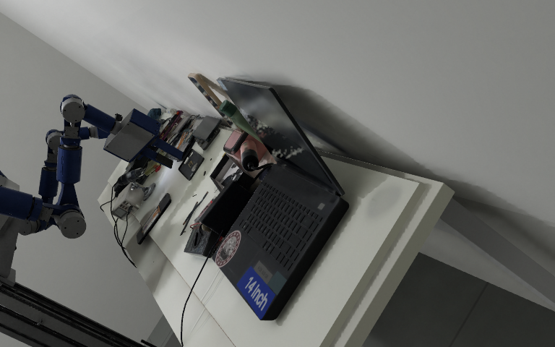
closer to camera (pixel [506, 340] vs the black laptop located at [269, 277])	the black laptop located at [269, 277]
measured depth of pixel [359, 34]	0.6 m
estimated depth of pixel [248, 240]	1.2 m
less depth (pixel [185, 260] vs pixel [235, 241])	pixel [235, 241]
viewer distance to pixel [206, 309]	1.3 m
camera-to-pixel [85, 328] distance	2.0 m
